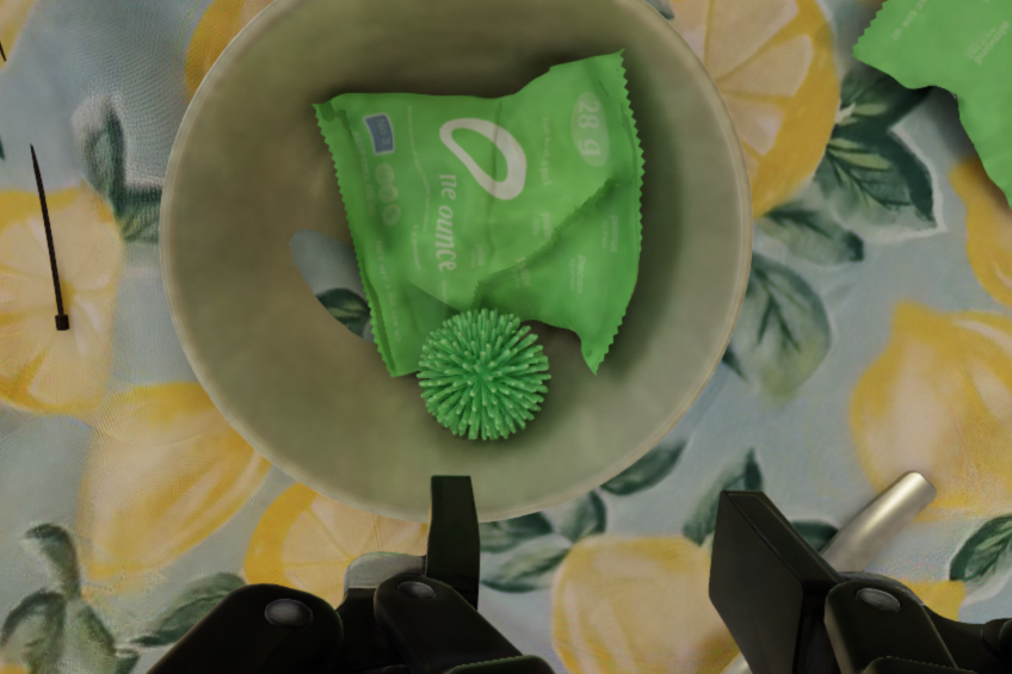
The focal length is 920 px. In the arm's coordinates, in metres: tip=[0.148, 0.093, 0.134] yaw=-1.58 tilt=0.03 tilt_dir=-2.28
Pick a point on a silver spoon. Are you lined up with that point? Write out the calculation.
Silver spoon: at (861, 549)
Where the gripper would land: (524, 370)
Gap right in the picture ≈ 0.122 m
Gap up in the picture ≈ -0.071 m
Picture right, in the arm's axes = (cos(yaw), sin(yaw)) = (cos(-1.58), sin(-1.58)) = (-0.009, -1.000)
Picture up, in the arm's axes = (-sin(yaw), cos(yaw)) = (1.000, -0.009)
Move = gap right · picture right + gap up · picture up = 0.122 · (-0.009, -1.000) + (-0.071) · (1.000, -0.009) = (-0.072, -0.121) m
Target = tip + move = (0.148, 0.093) + (-0.072, -0.121) = (0.076, -0.028) m
Length of the move = √((-0.072)² + (-0.121)²) = 0.141 m
Lined up (within 0.02 m)? 0.141 ≥ 0.02, so no
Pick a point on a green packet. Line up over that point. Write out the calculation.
Green packet: at (557, 224)
Where the gripper would land: (524, 370)
Gap right in the picture ≈ 0.007 m
Gap up in the picture ≈ 0.041 m
Picture right, in the arm's axes = (cos(yaw), sin(yaw)) = (cos(-1.58), sin(-1.58)) = (-0.009, -1.000)
Picture up, in the arm's axes = (-sin(yaw), cos(yaw)) = (1.000, -0.009)
Move = gap right · picture right + gap up · picture up = 0.007 · (-0.009, -1.000) + 0.041 · (1.000, -0.009) = (0.041, -0.007) m
Target = tip + move = (0.148, 0.093) + (0.041, -0.007) = (0.189, 0.086) m
Length of the move = √(0.041² + (-0.007)²) = 0.042 m
Lined up already (within 0.02 m)? 0.042 ≥ 0.02, so no
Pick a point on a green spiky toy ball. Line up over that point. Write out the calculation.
Green spiky toy ball: at (466, 394)
Where the gripper would land: (524, 370)
Gap right in the picture ≈ -0.018 m
Gap up in the picture ≈ -0.004 m
Picture right, in the arm's axes = (cos(yaw), sin(yaw)) = (cos(-1.58), sin(-1.58)) = (-0.009, -1.000)
Picture up, in the arm's axes = (-sin(yaw), cos(yaw)) = (1.000, -0.009)
Move = gap right · picture right + gap up · picture up = -0.018 · (-0.009, -1.000) + (-0.004) · (1.000, -0.009) = (-0.004, 0.018) m
Target = tip + move = (0.148, 0.093) + (-0.004, 0.018) = (0.144, 0.111) m
Length of the move = √((-0.004)² + 0.018²) = 0.018 m
Lined up already (within 0.02 m)? 0.018 < 0.02, so yes
